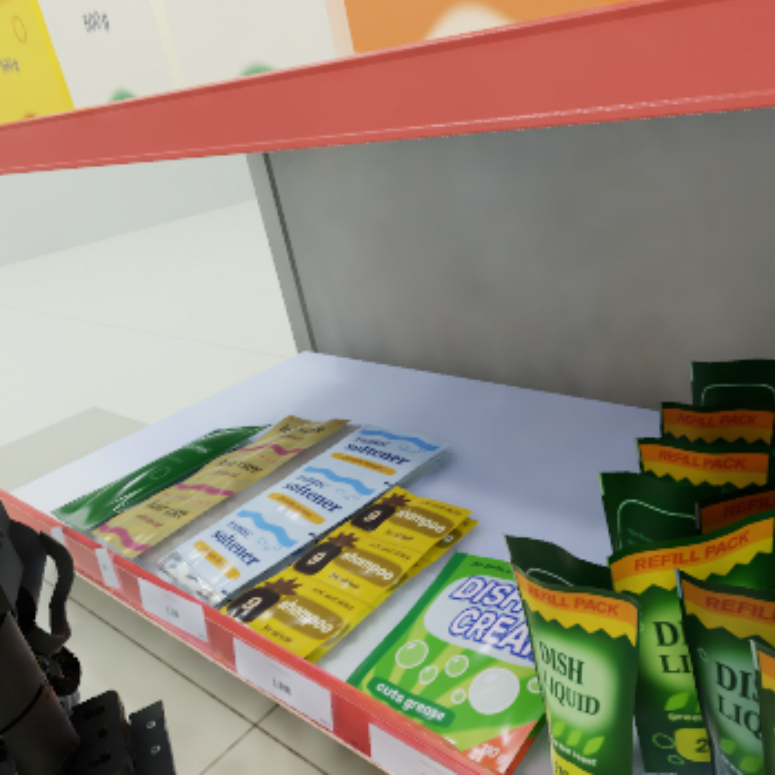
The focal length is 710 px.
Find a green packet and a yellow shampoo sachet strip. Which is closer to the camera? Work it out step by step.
Green packet: pixel (158, 478), depth ≈ 74.7 cm
Yellow shampoo sachet strip: pixel (369, 576), depth ≈ 56.4 cm
Compare the depths: 56.4 < 74.7
Closer: yellow shampoo sachet strip
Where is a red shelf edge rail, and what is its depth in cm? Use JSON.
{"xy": [345, 711], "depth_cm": 45.8}
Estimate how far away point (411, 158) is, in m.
0.855
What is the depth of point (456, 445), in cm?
77.0
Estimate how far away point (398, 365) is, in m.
1.020
